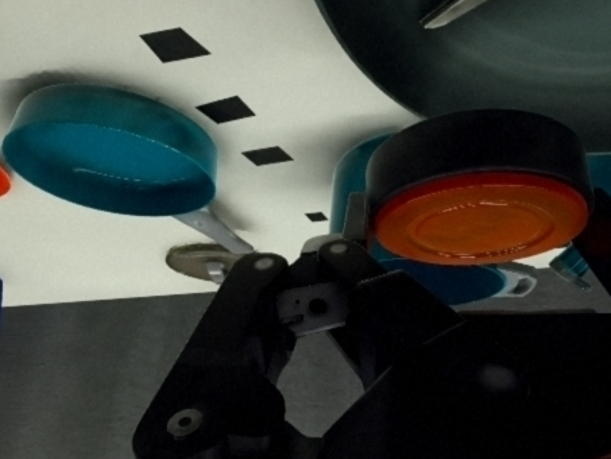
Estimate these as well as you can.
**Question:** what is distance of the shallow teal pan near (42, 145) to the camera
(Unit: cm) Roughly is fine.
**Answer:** Estimated at 32 cm.

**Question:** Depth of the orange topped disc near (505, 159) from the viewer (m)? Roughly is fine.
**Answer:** Close to 0.12 m.

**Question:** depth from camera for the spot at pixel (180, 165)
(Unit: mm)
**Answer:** Its depth is about 332 mm.

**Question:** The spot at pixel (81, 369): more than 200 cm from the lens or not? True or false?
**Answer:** False.

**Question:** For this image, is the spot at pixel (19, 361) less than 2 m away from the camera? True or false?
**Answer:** True.

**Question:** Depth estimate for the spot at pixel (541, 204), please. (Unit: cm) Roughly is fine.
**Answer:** Roughly 13 cm.

